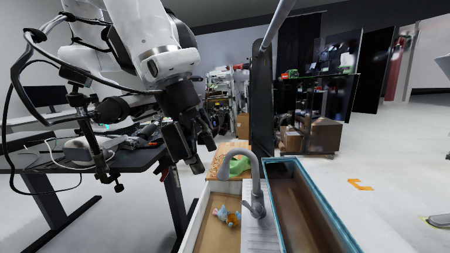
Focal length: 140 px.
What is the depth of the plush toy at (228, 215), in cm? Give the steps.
Actual size: about 7.3 cm
Edge pixels: (220, 209), (237, 222)
Size in pixels = sqrt((237 - 220)^2 + (222 - 209)^2) = 21 px
Distance = focal length * actual size / size in pixels = 140 * 7.3 / 21 = 48.7 cm
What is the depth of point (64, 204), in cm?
137.5
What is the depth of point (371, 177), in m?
1.361
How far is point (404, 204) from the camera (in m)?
1.064
